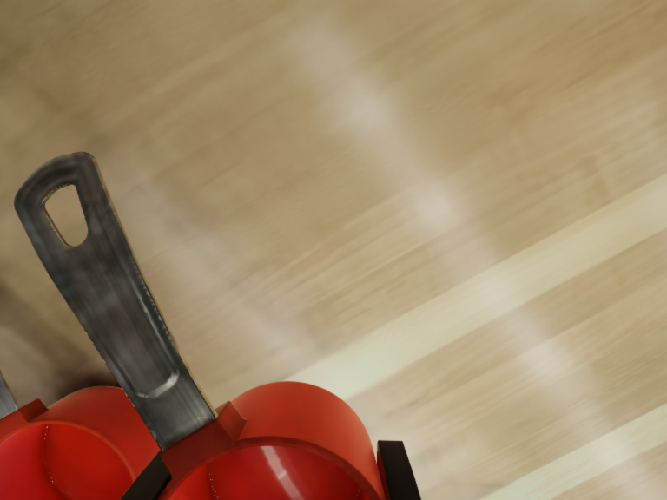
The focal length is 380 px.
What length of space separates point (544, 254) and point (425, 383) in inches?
3.32

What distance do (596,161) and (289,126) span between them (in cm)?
13.4

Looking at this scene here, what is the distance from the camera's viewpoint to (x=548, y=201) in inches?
6.74

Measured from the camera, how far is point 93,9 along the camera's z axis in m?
0.128

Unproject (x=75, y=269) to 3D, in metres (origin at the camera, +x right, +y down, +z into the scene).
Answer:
(-0.054, 0.004, 0.080)

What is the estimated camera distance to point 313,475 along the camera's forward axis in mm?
112

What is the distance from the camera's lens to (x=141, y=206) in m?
0.149

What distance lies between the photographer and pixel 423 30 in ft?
0.470

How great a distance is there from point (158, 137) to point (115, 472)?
0.482 ft

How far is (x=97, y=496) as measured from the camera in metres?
0.171

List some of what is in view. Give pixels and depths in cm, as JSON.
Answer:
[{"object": "red measuring cup", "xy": [139, 347], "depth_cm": 7.9}]

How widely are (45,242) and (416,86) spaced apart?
131 mm

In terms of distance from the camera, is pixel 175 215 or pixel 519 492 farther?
pixel 519 492

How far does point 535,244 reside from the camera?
0.177 metres

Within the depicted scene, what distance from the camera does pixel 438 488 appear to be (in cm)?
21.6

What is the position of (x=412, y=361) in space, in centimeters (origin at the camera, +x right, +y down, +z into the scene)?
(3.9, 5.5, 18.8)

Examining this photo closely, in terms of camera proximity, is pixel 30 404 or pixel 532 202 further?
pixel 532 202

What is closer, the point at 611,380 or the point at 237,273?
the point at 237,273
